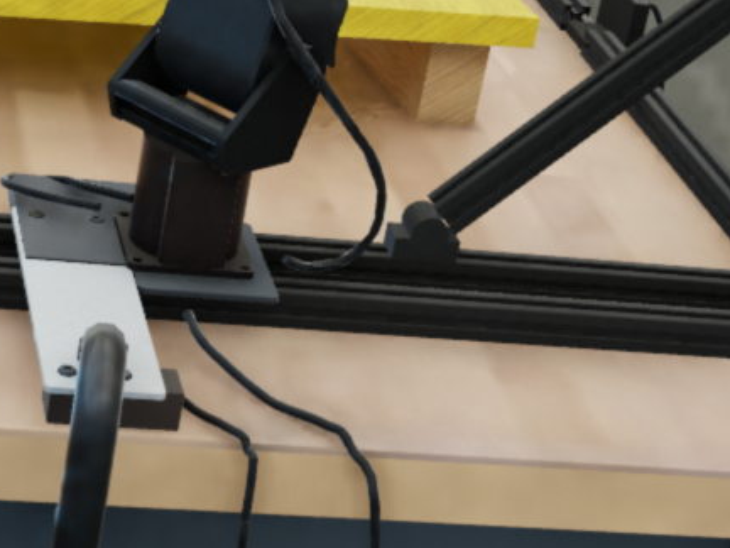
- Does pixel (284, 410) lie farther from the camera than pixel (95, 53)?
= no
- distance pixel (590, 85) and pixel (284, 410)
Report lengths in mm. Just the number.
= 266
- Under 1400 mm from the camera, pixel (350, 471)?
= yes
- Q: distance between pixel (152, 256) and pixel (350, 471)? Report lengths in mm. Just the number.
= 162
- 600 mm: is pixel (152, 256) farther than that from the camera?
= yes
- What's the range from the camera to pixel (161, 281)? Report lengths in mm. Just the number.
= 1169
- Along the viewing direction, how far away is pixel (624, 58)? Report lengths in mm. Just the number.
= 1248
